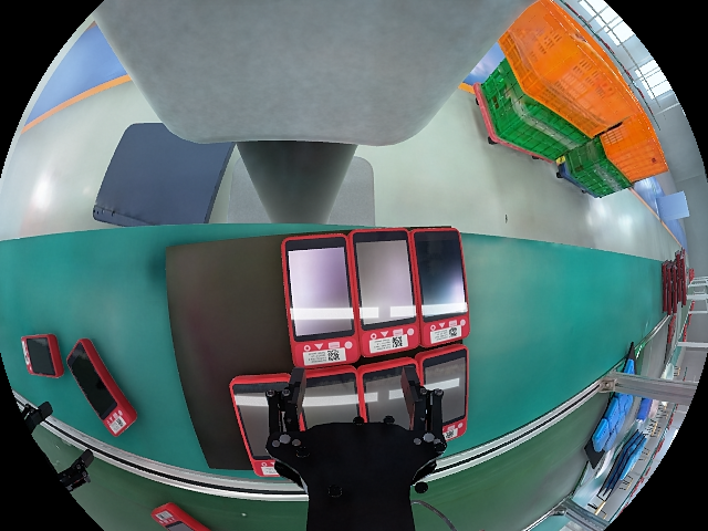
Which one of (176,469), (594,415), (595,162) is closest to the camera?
(176,469)

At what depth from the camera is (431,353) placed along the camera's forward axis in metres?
0.24

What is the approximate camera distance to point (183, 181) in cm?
76.2

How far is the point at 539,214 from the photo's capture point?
4.239 feet

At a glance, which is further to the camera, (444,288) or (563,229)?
(563,229)

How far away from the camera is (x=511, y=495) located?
0.27 meters

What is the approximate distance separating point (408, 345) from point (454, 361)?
2.34 inches

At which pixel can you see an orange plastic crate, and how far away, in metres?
(550,59), 0.522 metres

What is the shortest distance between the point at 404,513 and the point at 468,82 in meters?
2.01

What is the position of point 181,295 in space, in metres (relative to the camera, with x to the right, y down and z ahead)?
(-0.173, 0.031, 0.211)

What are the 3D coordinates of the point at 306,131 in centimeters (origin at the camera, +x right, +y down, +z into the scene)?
(-2.5, -7.2, 12.0)

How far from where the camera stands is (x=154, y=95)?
7.0cm

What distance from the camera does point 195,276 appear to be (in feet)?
0.71

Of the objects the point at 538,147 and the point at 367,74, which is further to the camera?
the point at 538,147

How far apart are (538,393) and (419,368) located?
27.0cm

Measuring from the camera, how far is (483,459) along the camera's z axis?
0.856ft

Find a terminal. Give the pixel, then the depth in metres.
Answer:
(326,260), 0.223 metres

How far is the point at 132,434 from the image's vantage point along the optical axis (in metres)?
0.18

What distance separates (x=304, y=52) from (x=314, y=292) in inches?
7.20
